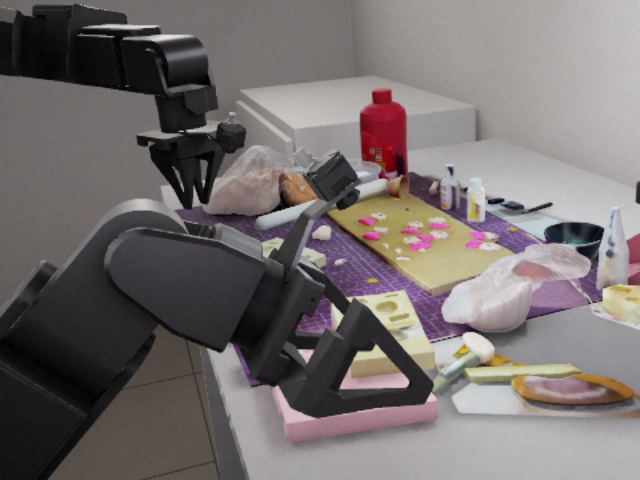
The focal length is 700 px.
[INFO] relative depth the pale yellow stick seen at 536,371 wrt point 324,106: -1.16 meters
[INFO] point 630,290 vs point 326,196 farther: Point 630,290
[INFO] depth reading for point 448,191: 1.09 meters
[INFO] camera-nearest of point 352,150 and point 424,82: Point 352,150
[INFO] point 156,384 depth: 2.13 meters
